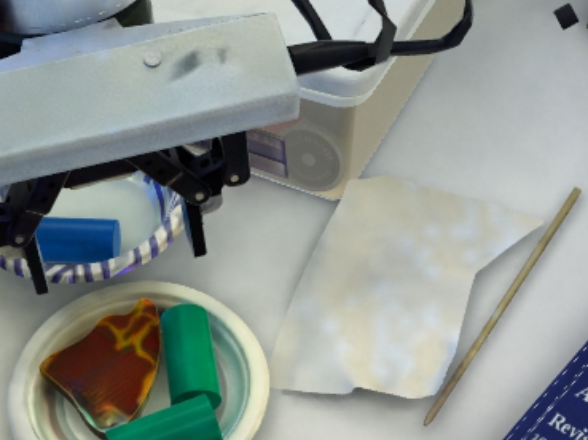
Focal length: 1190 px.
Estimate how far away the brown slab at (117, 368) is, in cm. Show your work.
Actual span ≈ 6.7 cm
Edge pixels: (71, 403), (160, 337)
Span in the image = √((160 - 71)² + (403 - 337)²) = 111 px
Distance from the camera = focal length · actual span / span in the image = 1190 · 6.7 / 111 = 71.8 cm
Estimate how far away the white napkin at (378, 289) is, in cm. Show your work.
Actual span ≈ 10.2 cm
Edge pixels: (311, 256), (460, 331)
Span in the image = √((460 - 311)² + (331 - 256)²) = 167 px
Distance from the camera = focal length · actual span / span in the image = 1190 · 10.2 / 167 = 72.7 cm
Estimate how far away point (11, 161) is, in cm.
42.2
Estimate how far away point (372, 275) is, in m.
0.741
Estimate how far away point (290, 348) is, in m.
0.714
